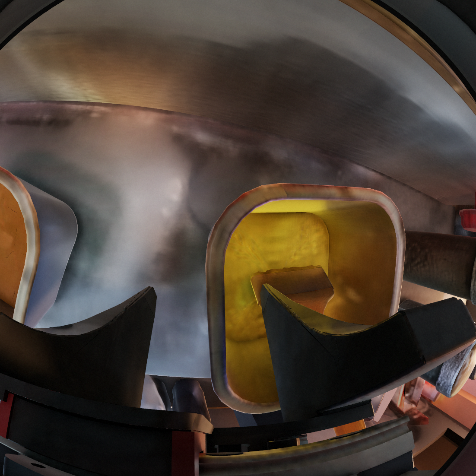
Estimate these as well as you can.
(1) Which is the shorter reach from the fingertips, point 99,159 or point 445,141? Reply in plain English.
Solution: Of point 99,159 and point 445,141, the fingers are closer to point 99,159.
